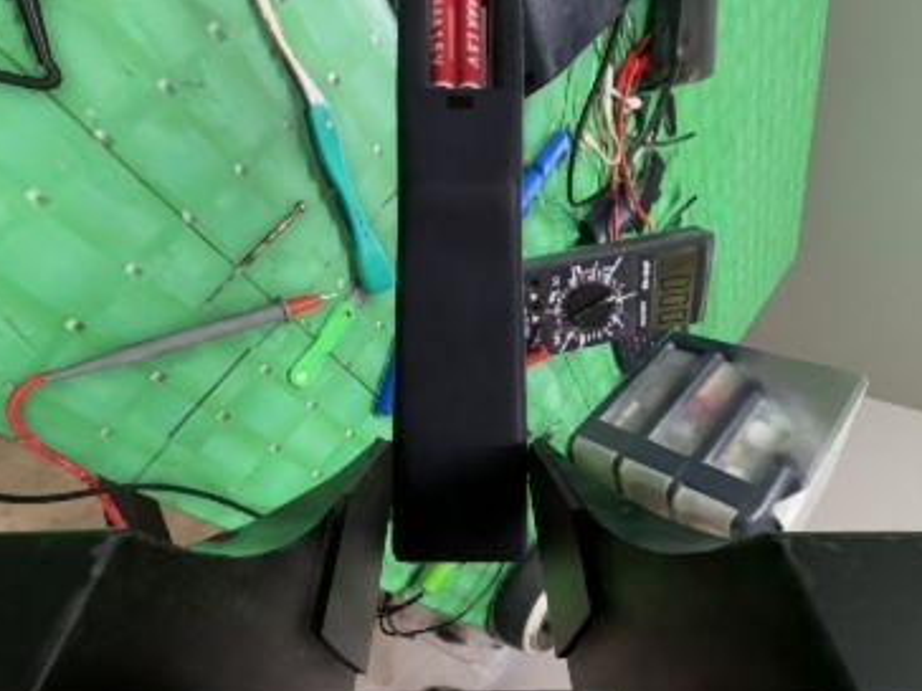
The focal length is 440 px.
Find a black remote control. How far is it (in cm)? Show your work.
Pixel: (444, 191)
Opposite edges: (395, 246), (521, 246)
Apparent size = 521 - 395 = 126 px
Physical size ≈ 4.4 cm
Depth = focal length * physical size / apparent size = 440 * 4.4 / 126 = 15.4 cm
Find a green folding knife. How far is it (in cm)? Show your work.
Pixel: (305, 373)
Opposite edges: (294, 387), (360, 288)
Apparent size = sqrt((360 - 294)^2 + (387 - 288)^2) = 119 px
Physical size ≈ 8.0 cm
Depth = focal length * physical size / apparent size = 440 * 8.0 / 119 = 29.6 cm
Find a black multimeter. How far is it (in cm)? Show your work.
Pixel: (659, 279)
Opposite edges: (610, 240), (629, 338)
Apparent size = sqrt((629 - 610)^2 + (338 - 240)^2) = 100 px
Physical size ≈ 8.7 cm
Depth = focal length * physical size / apparent size = 440 * 8.7 / 100 = 38.3 cm
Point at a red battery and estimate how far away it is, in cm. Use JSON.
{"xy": [464, 18], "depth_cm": 15.4}
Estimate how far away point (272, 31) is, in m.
0.219
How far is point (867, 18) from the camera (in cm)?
65.6
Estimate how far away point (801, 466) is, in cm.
44.5
